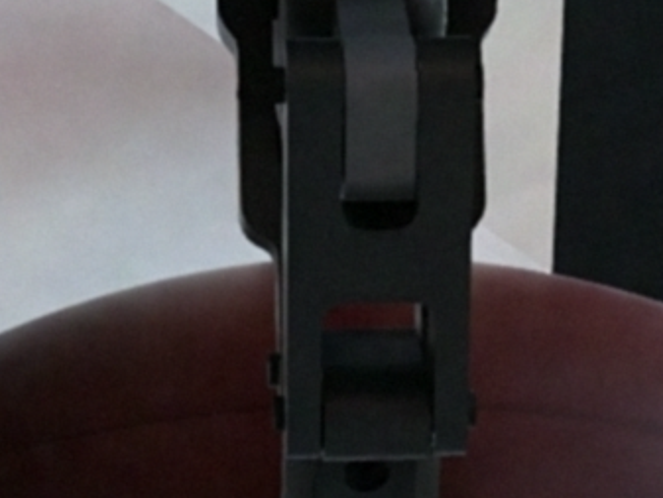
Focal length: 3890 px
Input: Depth of the spot at pixel column 620, row 239 from the viewer?
Output: 995 millimetres
Input: From the camera's point of view, is the spot at pixel column 162, row 124 or the spot at pixel column 286, row 50 farther away?
Output: the spot at pixel column 162, row 124
Input: Is the spot at pixel column 355, row 388 less than 1000 millimetres away from where the picture was taken?
Output: yes
Input: I'd like the distance from the camera to the spot at pixel column 504, row 439.
Output: 585 millimetres
